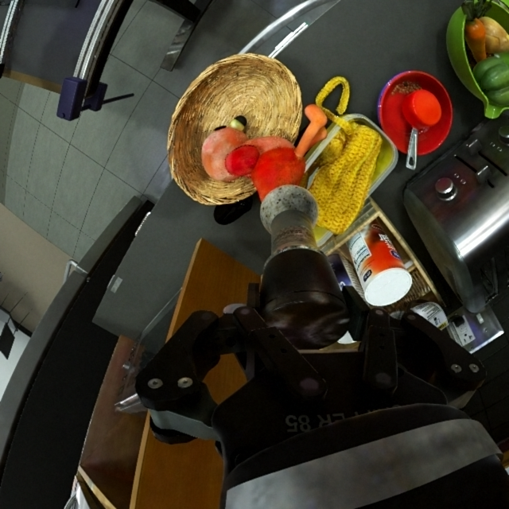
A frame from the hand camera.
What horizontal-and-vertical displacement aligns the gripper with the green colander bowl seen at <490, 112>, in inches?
Adjust 14.0 in right and 9.1 in up.
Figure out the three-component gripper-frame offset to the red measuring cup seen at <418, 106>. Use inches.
Move 8.4 in right, 8.2 in up and 7.2 in forward.
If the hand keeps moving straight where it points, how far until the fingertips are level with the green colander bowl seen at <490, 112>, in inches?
Close to 5.8 in.
